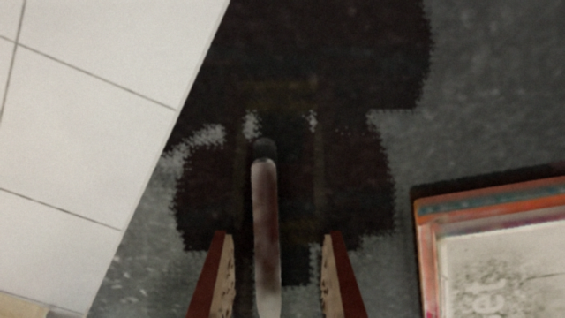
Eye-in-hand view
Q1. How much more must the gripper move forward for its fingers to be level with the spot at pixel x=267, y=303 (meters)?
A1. Around 0.007 meters to go.

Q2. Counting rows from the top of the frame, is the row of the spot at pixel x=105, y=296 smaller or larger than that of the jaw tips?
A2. The row number is larger for the spot at pixel x=105, y=296.

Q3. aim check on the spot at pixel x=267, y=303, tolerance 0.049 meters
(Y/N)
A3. Y

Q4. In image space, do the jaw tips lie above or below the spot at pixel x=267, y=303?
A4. In the photo, the jaw tips are above the spot at pixel x=267, y=303.

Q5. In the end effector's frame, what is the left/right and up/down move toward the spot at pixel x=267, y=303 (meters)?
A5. You'd move 0.004 meters left and 0.024 meters down.

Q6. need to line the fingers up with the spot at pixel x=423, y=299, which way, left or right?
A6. I'd say right.

